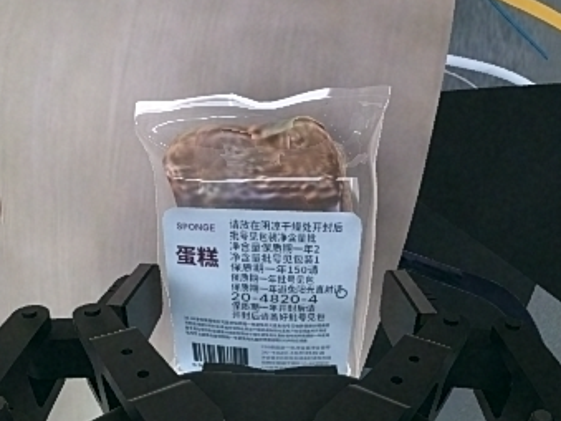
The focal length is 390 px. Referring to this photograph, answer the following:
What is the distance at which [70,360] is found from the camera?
0.10 m

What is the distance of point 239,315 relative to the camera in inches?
5.34

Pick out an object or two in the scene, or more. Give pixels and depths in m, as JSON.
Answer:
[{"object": "bread", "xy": [258, 287], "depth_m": 0.133}]

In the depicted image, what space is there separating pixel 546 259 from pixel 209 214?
0.739ft

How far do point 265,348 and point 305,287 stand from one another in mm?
29

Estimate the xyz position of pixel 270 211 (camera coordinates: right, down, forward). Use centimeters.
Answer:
(-0.3, 0.0, 12.7)

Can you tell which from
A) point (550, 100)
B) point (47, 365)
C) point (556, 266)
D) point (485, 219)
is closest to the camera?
point (47, 365)

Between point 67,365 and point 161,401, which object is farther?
point 67,365

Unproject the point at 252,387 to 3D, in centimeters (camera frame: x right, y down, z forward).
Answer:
(-0.6, 3.7, 7.8)

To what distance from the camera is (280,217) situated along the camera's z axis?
128 mm

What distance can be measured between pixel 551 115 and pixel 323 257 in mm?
227

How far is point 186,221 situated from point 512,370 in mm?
108

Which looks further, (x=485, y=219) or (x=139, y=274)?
(x=485, y=219)

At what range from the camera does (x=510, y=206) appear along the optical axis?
0.909 feet

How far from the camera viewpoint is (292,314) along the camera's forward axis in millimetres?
136

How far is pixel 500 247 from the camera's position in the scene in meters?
0.28

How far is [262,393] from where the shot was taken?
0.250 feet

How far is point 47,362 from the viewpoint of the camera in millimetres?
93
